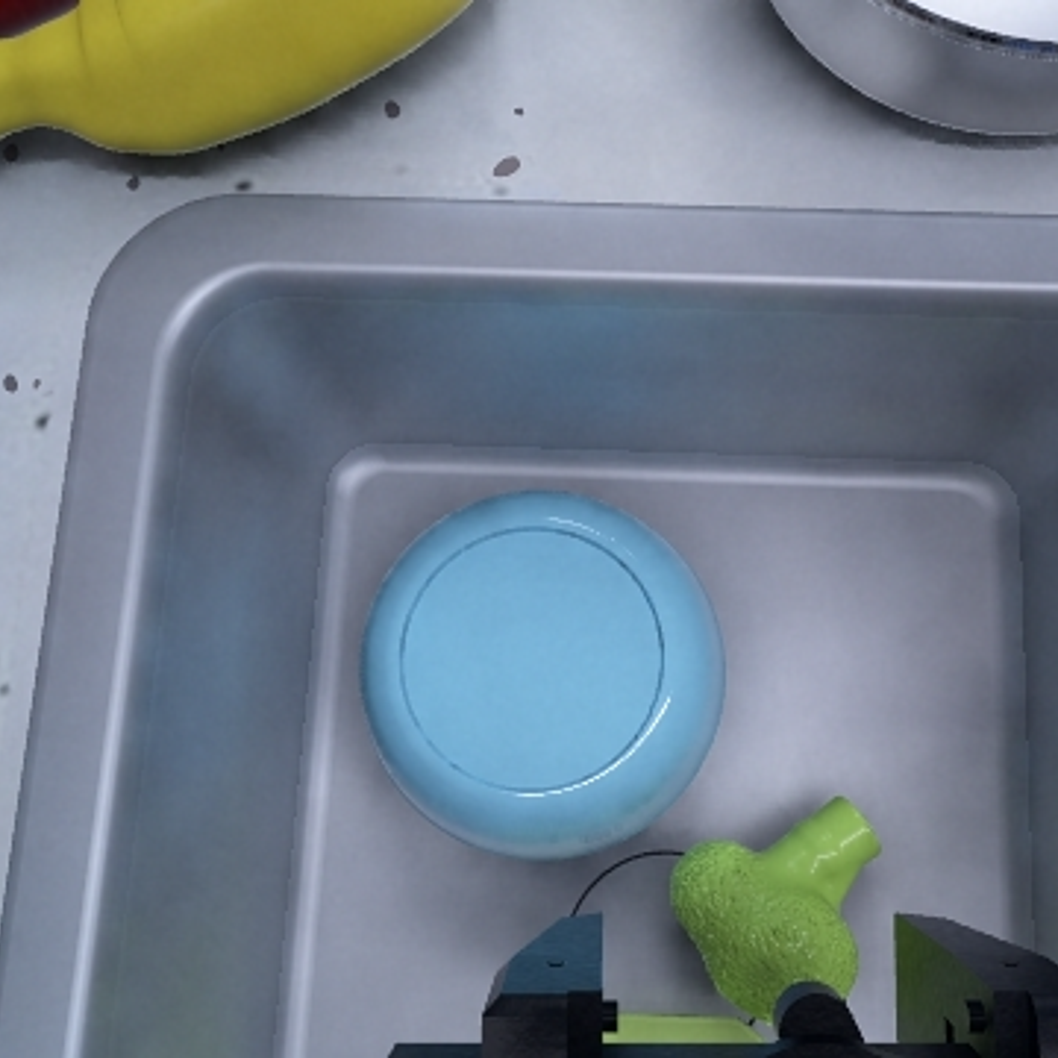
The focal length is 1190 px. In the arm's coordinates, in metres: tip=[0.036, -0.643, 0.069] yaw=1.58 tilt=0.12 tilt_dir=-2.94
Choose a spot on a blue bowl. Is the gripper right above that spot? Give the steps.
Blue bowl: pixel (551, 603)
Spot straight below the gripper: (736, 968)
Offset right in the image ≈ -0.034 m
Offset up in the image ≈ 0.066 m
Image right, in the arm's axes = (cos(yaw), sin(yaw)) = (cos(1.58), sin(1.58)) = (-0.009, 1.000)
Image up, in the arm's axes = (-sin(yaw), cos(yaw)) = (-1.000, -0.009)
Move = offset right × image right + offset up × image up = -0.034 × (-0.009, 1.000) + 0.066 × (-1.000, -0.009) = (-0.066, -0.035) m
Goal = tip + move = (0.036, -0.643) + (-0.066, -0.035) = (-0.030, -0.678) m
Length of the move = √((-0.066)² + (-0.035)²) = 0.075 m
Lined up (within 0.02 m)? 0.075 ≥ 0.02, so no
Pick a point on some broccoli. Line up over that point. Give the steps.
Broccoli: pixel (727, 900)
Spot straight below the gripper: (736, 968)
Offset right in the image ≈ -0.002 m
Offset up in the image ≈ 0.012 m
Image right, in the arm's axes = (cos(yaw), sin(yaw)) = (cos(1.58), sin(1.58)) = (-0.009, 1.000)
Image up, in the arm's axes = (-sin(yaw), cos(yaw)) = (-1.000, -0.009)
Move = offset right × image right + offset up × image up = -0.002 × (-0.009, 1.000) + 0.012 × (-1.000, -0.009) = (-0.012, -0.002) m
Goal = tip + move = (0.036, -0.643) + (-0.012, -0.002) = (0.024, -0.645) m
Length of the move = √((-0.012)² + (-0.002)²) = 0.012 m
Lined up before the move (within 0.02 m)? 0.012 < 0.02, so yes
